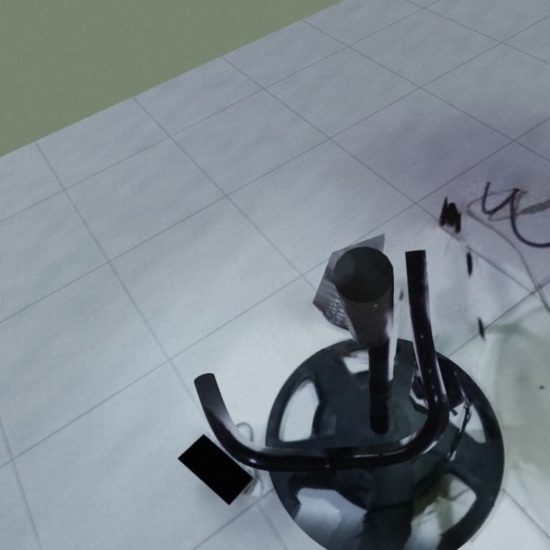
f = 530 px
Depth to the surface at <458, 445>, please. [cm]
101.2

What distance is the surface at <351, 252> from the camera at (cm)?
55.4

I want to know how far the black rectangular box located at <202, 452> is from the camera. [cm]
108.0

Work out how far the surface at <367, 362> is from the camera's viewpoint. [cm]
115.0

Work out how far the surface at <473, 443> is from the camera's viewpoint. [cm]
101.3

